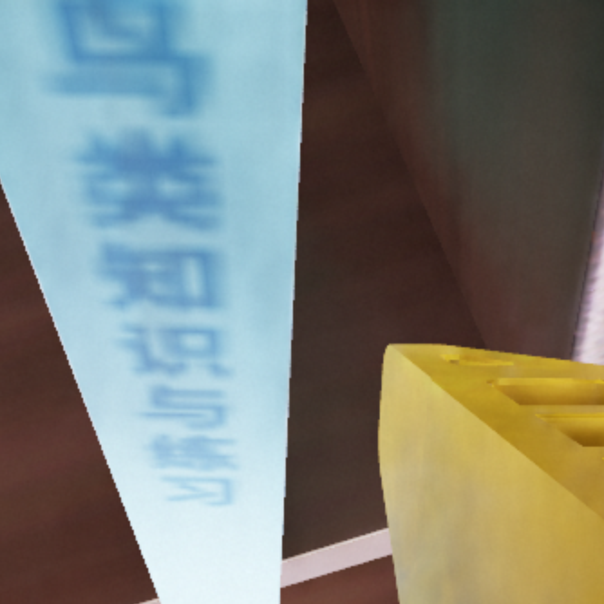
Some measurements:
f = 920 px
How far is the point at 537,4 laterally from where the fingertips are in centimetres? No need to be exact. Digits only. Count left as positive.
-5
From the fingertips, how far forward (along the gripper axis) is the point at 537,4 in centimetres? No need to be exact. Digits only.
6
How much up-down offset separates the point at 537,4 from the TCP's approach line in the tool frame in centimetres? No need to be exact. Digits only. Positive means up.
+3
